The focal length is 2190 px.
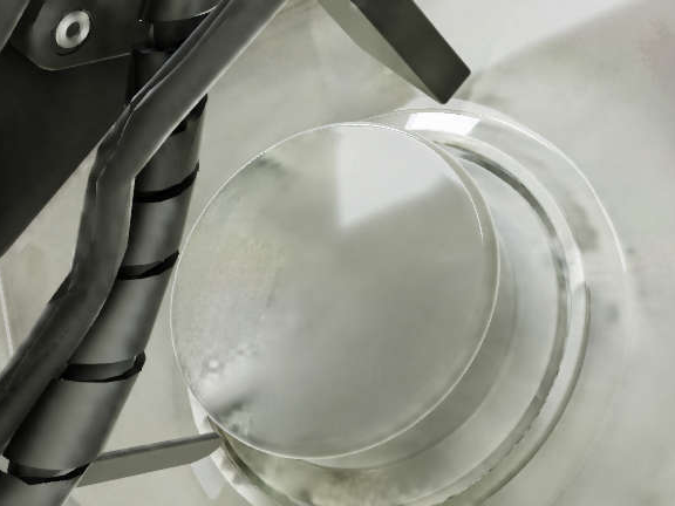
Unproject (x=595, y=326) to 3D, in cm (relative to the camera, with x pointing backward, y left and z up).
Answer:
(-40.3, -4.7, -1.3)

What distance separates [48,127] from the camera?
286 millimetres

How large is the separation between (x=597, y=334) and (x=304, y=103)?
8.7cm

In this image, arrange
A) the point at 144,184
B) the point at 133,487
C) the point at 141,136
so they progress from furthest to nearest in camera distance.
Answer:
1. the point at 133,487
2. the point at 144,184
3. the point at 141,136

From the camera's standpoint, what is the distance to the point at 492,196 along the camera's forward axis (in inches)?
16.34

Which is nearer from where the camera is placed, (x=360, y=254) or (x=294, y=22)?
(x=360, y=254)

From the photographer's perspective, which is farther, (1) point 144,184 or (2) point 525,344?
(2) point 525,344

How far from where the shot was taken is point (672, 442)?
392 mm

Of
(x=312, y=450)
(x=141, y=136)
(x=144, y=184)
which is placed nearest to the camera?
(x=141, y=136)

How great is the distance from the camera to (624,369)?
40.1 cm

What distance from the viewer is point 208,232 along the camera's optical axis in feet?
1.35

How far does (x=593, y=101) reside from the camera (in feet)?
1.39

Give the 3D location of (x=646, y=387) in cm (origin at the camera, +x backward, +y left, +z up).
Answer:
(-39.8, -5.6, -2.4)

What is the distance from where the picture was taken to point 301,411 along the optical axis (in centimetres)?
38.9

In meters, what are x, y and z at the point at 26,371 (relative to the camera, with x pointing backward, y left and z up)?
(-0.289, 0.041, -0.016)

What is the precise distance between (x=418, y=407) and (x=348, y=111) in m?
0.09

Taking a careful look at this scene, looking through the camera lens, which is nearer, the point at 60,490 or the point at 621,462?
the point at 60,490

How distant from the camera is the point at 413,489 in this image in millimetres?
400

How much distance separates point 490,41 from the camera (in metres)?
0.44

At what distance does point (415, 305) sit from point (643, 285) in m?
0.05

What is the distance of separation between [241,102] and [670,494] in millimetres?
129

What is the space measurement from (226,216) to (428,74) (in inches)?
3.24

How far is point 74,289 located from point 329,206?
0.12 metres
